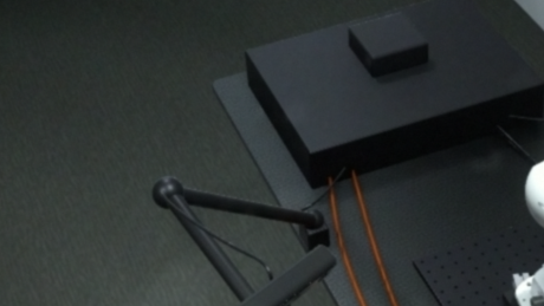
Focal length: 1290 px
Operator: Camera-to-spot at (299, 155) range?
Robot: 2.4m
Operator: Camera-to-spot at (200, 282) range?
Robot: 3.3m
Operator: Camera-to-spot at (272, 215) range?
Robot: 2.0m
